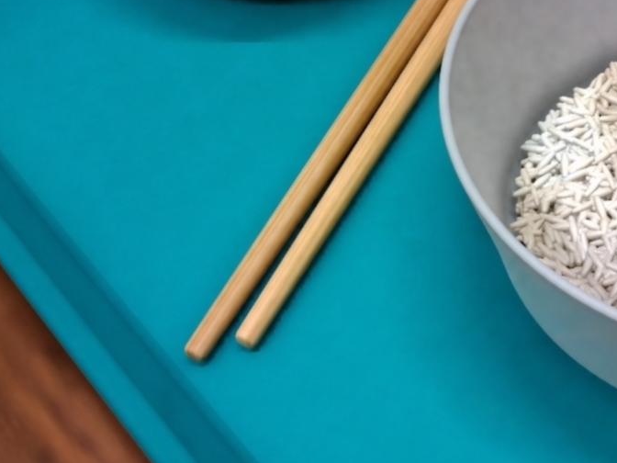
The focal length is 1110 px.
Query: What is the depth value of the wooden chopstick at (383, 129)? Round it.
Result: 26cm
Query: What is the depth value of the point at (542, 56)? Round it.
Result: 24cm
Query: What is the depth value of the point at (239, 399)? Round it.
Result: 23cm
